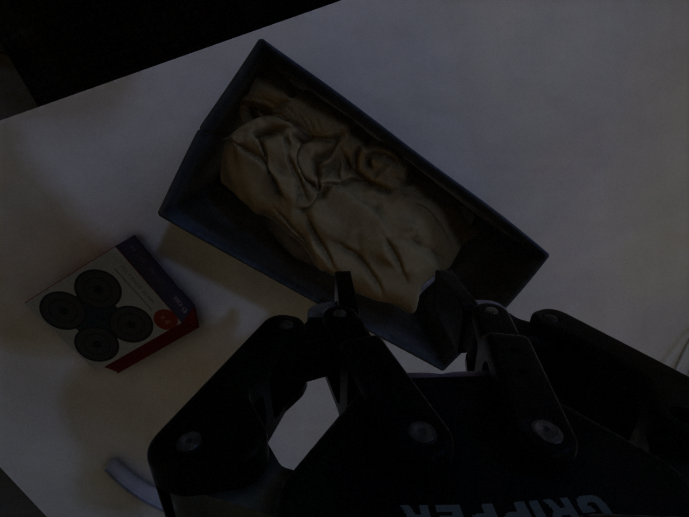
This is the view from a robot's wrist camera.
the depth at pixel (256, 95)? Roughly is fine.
27 cm
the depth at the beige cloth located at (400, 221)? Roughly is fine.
28 cm
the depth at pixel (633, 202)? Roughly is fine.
42 cm
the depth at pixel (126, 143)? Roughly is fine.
37 cm
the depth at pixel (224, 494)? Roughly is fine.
7 cm
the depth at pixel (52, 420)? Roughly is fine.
49 cm
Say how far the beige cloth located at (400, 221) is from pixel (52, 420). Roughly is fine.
56 cm
